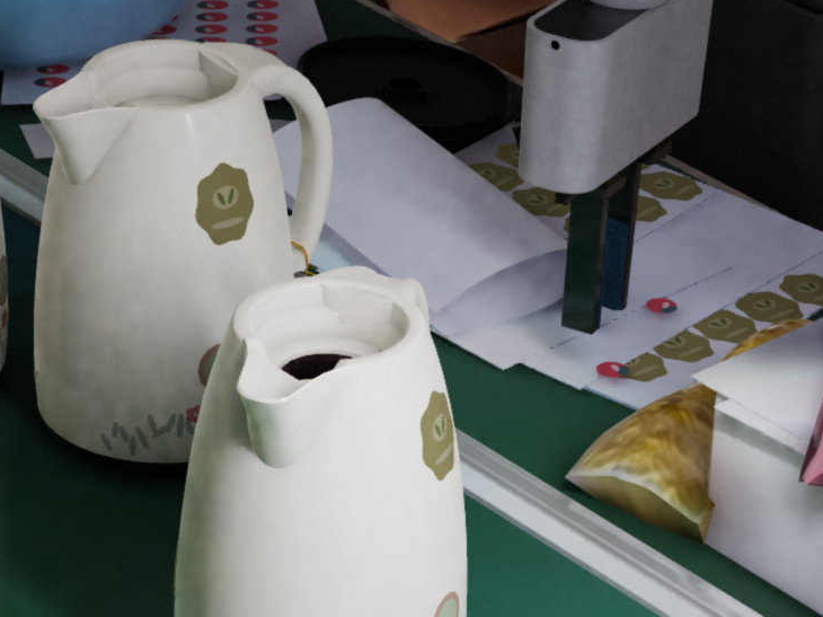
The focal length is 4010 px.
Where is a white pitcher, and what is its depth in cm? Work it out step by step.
Location: (161, 178)
Edges: (182, 39), (184, 472)
Apparent size = √((184 - 182)² + (472 - 39)²) = 433 px
Actual size ≈ 23.2 cm
Distance = focal length × actual size / apparent size = 4010 × 23.2 / 433 = 214.9 cm
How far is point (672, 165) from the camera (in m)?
2.516
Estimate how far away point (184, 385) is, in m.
2.123
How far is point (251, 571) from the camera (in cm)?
187.8
